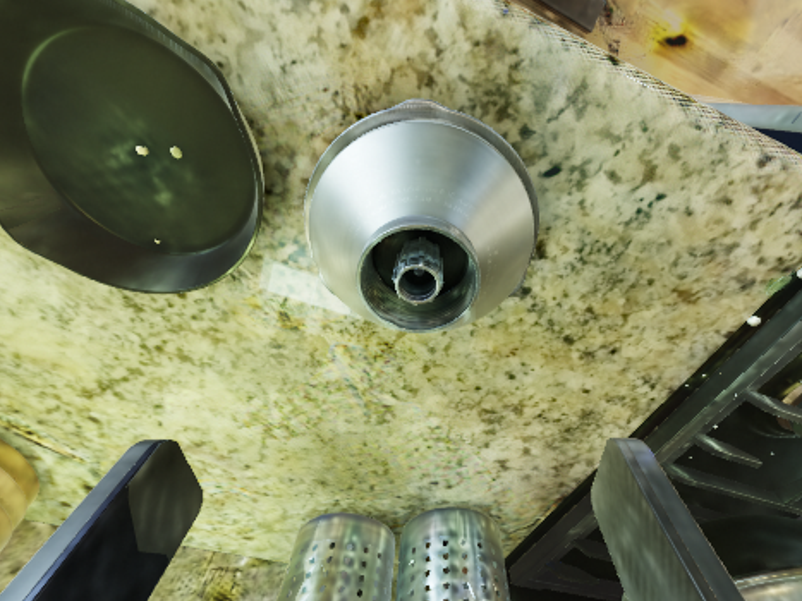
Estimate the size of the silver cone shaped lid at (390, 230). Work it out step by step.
True span: about 12.7 cm
Opposite edges: (314, 261), (530, 175)
Span in the image = sqrt((530 - 314)^2 + (261 - 175)^2) = 232 px
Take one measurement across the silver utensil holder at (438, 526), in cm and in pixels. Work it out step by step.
True span: about 11.3 cm
Opposite edges: (398, 562), (504, 562)
Span in the image = 504 - 398 = 106 px
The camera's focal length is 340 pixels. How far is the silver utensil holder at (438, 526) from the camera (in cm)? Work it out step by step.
Distance = focal length * true span / span in the image = 340 * 11.3 / 106 = 36.2 cm
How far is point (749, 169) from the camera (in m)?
0.21
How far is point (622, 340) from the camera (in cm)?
27.6
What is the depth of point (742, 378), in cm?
26.5
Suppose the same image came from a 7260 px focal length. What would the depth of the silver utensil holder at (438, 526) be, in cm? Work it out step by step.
Distance = focal length * true span / span in the image = 7260 * 11.3 / 106 = 773.9 cm
